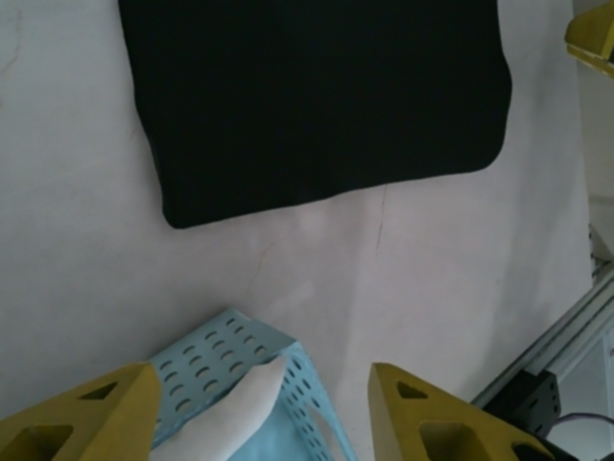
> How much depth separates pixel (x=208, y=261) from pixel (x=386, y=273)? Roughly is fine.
0.08 m.
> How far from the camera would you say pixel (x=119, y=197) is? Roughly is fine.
0.23 m.
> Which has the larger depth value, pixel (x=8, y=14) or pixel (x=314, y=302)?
Pixel (x=314, y=302).
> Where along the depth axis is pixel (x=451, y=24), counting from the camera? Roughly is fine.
0.30 m.
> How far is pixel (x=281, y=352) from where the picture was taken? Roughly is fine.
0.20 m.
